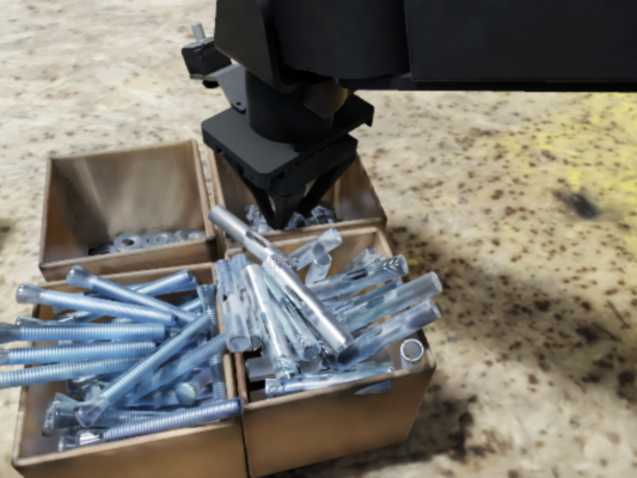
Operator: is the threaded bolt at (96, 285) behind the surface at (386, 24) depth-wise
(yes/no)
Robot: Yes
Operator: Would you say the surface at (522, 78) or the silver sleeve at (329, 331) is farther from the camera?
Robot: silver sleeve at (329, 331)
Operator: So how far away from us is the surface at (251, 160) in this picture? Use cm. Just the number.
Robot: 34.2
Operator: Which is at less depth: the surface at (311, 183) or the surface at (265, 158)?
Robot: surface at (265, 158)
